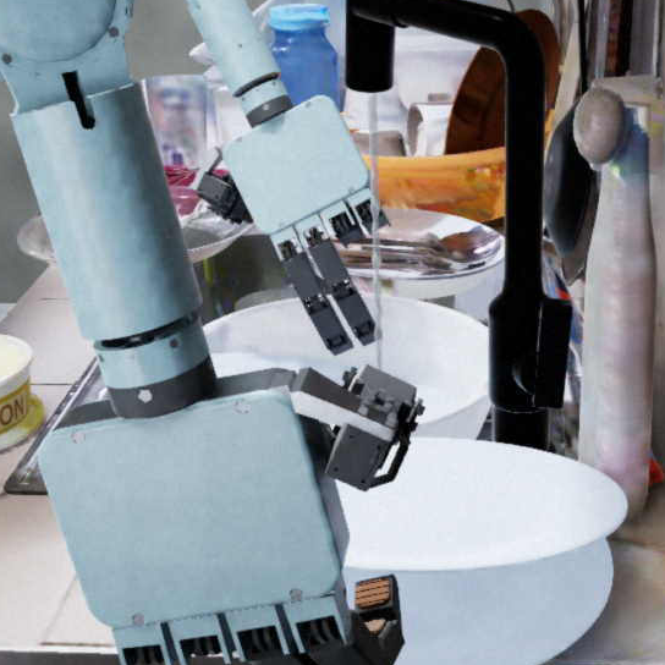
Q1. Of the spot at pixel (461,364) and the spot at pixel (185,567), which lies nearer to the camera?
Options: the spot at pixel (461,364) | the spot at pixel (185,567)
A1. the spot at pixel (185,567)

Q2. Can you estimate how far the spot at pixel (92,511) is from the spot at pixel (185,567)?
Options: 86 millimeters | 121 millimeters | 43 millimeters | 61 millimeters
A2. 43 millimeters

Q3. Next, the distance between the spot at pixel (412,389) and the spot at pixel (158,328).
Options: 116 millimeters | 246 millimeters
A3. 116 millimeters

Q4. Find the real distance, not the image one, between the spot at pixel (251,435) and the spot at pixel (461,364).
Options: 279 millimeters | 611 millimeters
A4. 611 millimeters

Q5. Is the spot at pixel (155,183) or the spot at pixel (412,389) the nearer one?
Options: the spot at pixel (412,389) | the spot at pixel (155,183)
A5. the spot at pixel (155,183)

